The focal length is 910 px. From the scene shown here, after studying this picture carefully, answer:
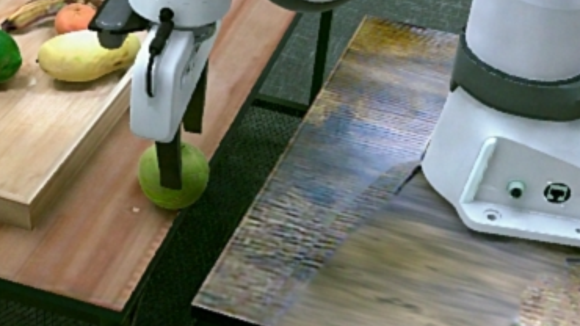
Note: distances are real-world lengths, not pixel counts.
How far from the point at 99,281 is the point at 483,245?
35.5cm

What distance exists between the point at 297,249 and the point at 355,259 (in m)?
0.050

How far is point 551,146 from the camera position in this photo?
30.00 inches

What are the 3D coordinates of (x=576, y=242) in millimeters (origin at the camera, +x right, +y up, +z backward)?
(253, -70, -788)

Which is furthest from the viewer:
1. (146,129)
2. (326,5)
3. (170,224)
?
(170,224)

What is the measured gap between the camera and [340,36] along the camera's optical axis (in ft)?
7.042

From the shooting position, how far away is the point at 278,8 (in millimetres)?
1264

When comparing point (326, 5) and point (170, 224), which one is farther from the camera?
point (170, 224)

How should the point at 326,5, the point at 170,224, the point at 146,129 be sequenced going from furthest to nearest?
the point at 170,224 → the point at 146,129 → the point at 326,5

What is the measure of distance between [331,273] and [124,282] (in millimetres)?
212

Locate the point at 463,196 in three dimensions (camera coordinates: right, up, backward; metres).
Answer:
(0.156, -0.030, -0.806)

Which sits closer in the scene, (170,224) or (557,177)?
(557,177)

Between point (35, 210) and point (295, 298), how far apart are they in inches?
11.78

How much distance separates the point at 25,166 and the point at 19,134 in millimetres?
56

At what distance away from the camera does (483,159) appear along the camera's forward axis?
2.541 ft

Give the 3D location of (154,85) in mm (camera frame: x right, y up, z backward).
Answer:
(-108, 62, -732)

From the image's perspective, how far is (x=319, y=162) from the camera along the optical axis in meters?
0.869

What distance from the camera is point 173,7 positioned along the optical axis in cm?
75.4

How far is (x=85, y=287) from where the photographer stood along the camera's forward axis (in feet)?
2.765

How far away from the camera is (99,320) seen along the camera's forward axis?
0.848 metres

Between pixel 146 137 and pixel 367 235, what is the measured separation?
20.8 cm

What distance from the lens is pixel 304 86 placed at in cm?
197.2

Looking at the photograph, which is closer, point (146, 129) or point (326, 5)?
point (326, 5)
